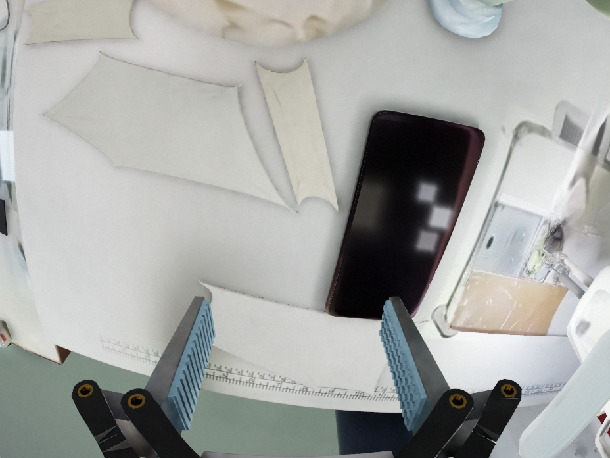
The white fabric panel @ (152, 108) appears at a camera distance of 19 cm.
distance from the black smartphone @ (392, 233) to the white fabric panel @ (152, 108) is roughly 18 cm
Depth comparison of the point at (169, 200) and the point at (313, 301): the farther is the point at (313, 301).
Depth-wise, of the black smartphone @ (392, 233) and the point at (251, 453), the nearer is the black smartphone @ (392, 233).
